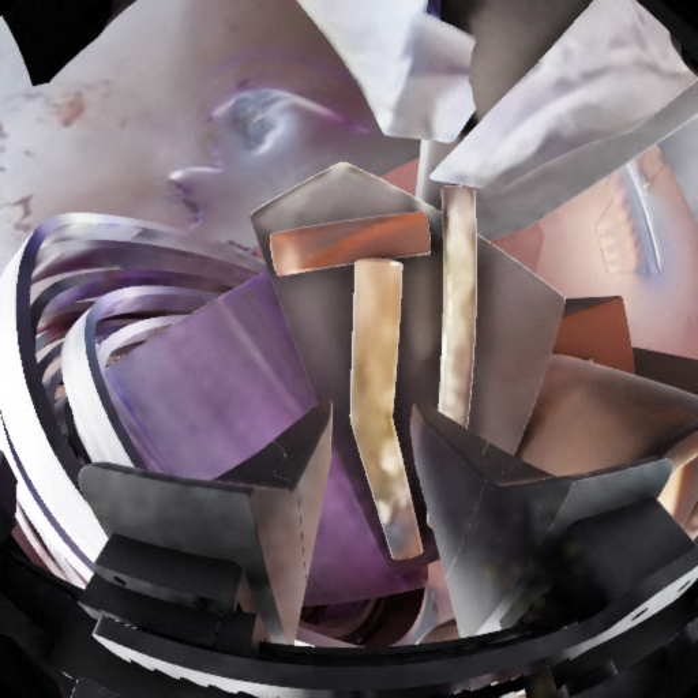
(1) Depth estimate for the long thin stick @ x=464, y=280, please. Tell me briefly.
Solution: Estimated at 130 mm.
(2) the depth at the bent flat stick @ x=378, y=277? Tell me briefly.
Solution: I'd estimate 122 mm.
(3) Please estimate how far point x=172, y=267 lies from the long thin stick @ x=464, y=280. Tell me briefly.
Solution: That's roughly 320 mm.
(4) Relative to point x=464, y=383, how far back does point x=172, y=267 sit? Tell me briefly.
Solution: 187 mm.
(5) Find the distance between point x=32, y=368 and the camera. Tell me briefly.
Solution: It's 86 mm away.
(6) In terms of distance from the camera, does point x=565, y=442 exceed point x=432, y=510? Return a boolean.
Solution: true
